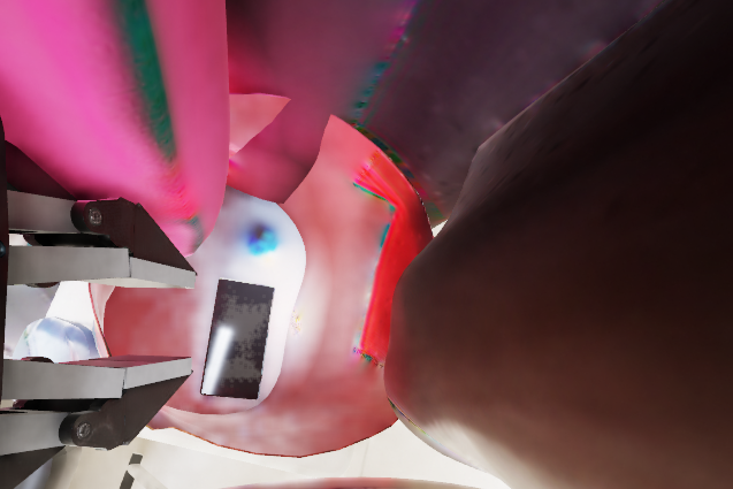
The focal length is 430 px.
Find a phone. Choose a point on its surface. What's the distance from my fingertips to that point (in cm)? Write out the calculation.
Where the fingertips would meet: at (158, 322), depth: about 15.9 cm
Phone: at (253, 312), depth: about 51.2 cm
Ahead = object depth - fingertip depth = 51.2 - 15.9 = 35.3 cm
Right of the fingertips: about -5.7 cm
Down from the fingertips: about 0.0 cm
Straight-line distance = sqrt(ahead^2 + right^2 + down^2) = sqrt(35.3^2 + (-5.7)^2 + 0.0^2) = 35.8 cm
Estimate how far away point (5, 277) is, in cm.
7.1
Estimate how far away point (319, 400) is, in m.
0.435
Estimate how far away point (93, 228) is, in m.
0.109
